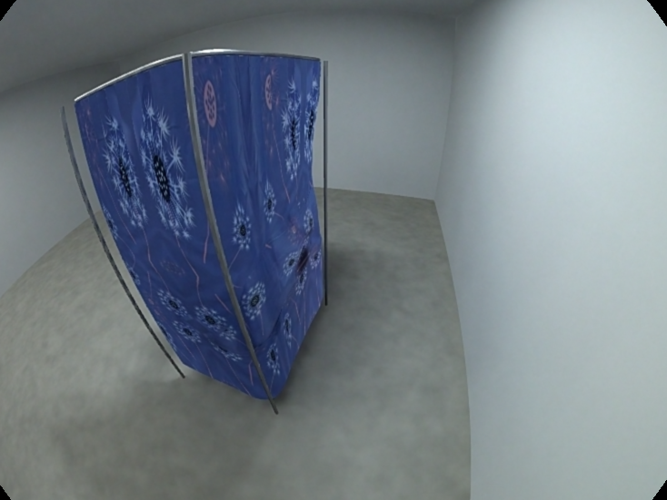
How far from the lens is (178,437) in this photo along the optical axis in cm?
138.2

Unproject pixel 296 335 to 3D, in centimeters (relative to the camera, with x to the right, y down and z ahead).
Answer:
(-25.0, 58.0, 182.3)

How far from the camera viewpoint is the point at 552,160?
1.032 meters

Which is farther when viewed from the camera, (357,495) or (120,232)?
(357,495)

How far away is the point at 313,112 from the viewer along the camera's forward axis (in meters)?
1.383

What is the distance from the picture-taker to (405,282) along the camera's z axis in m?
2.734

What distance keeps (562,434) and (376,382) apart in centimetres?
136.0

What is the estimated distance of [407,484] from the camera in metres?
1.219

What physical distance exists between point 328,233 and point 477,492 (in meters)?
3.057

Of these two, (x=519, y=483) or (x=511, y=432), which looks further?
(x=511, y=432)

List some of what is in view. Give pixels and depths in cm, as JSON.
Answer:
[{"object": "blue booth curtain", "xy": [147, 219], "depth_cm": 91.6}]

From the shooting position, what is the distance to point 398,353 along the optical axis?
2.052 metres

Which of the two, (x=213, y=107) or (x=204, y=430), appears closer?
(x=213, y=107)

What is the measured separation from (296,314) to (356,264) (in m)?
1.335

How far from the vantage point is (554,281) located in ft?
3.221

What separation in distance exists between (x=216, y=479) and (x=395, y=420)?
1.233 meters

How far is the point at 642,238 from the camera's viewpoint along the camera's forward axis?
0.470 metres

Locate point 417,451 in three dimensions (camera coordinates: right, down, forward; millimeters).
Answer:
(539, 1283, 1397)
